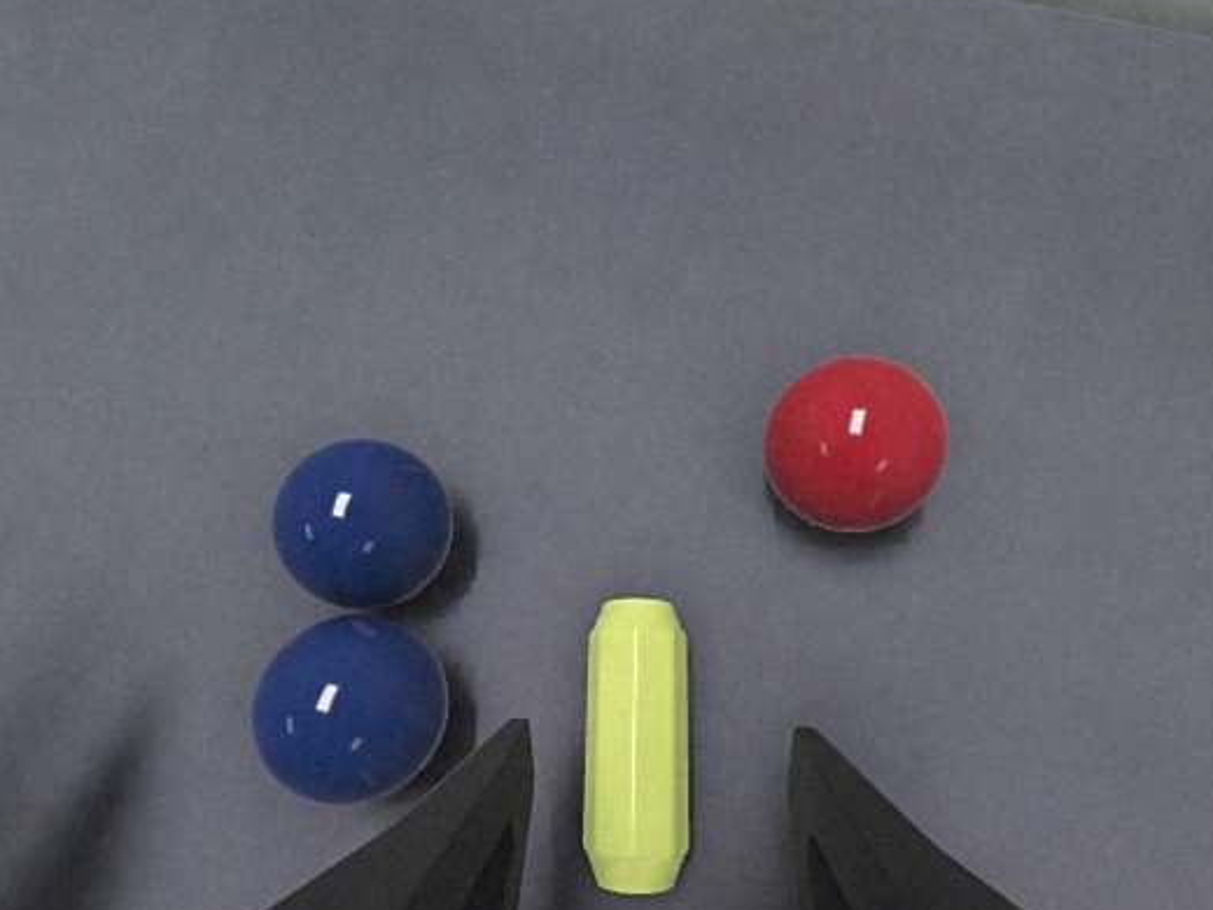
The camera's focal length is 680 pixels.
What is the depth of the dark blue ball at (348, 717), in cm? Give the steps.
True size ≈ 3.3 cm
Opposite edges: (348, 616), (348, 805)
Size in the image = 805 − 616 = 189 px
Distance from the camera = focal length × true size ÷ size in the image = 680 × 3.3 ÷ 189 = 11.9 cm
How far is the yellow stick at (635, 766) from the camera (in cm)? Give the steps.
True size ≈ 5.1 cm
Opposite edges: (635, 600), (635, 893)
Size in the image = 893 − 600 = 293 px
Distance from the camera = focal length × true size ÷ size in the image = 680 × 5.1 ÷ 293 = 11.8 cm
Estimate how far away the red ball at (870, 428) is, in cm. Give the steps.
True size ≈ 3.3 cm
Opposite edges: (790, 508), (921, 378)
Size in the image = √((921 − 790)² + (508 − 378)²) = 185 px
Distance from the camera = focal length × true size ÷ size in the image = 680 × 3.3 ÷ 185 = 12.1 cm
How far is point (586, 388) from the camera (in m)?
0.16
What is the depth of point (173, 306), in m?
0.18
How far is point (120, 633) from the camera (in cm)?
15.3
